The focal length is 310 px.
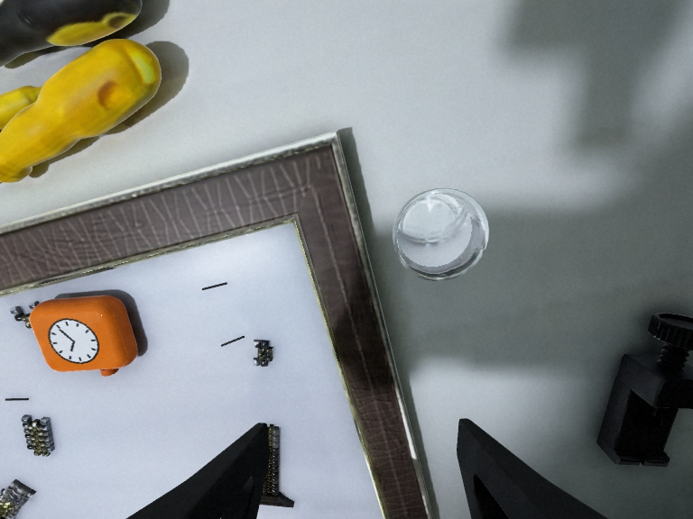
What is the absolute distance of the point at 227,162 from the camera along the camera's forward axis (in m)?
0.121

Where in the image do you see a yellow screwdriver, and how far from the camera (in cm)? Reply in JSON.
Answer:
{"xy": [54, 119], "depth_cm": 11.2}

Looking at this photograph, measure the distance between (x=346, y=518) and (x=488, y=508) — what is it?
0.448 feet

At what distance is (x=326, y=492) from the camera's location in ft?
0.573

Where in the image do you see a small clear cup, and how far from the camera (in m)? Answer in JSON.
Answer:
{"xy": [458, 240], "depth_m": 0.135}

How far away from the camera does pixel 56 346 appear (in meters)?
0.138

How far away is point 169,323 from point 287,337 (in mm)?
57

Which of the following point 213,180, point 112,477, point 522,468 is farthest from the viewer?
point 112,477

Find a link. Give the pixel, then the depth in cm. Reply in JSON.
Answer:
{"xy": [266, 353], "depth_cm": 14.8}

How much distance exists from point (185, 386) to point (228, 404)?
24mm

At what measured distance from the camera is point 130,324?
144mm

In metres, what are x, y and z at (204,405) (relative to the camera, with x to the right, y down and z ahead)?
(-0.074, 0.076, 0.160)

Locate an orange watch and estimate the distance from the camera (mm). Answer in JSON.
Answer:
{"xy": [104, 327], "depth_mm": 135}

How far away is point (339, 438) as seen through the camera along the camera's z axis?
16.4 centimetres

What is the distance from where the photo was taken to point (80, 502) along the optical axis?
0.594ft

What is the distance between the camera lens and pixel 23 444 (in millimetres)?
170

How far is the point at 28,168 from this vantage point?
0.129 m

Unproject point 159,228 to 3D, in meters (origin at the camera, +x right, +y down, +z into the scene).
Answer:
(-0.079, -0.013, 0.130)

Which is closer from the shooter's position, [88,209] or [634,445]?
[88,209]

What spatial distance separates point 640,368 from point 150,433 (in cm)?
24.4

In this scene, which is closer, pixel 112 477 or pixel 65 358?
pixel 65 358
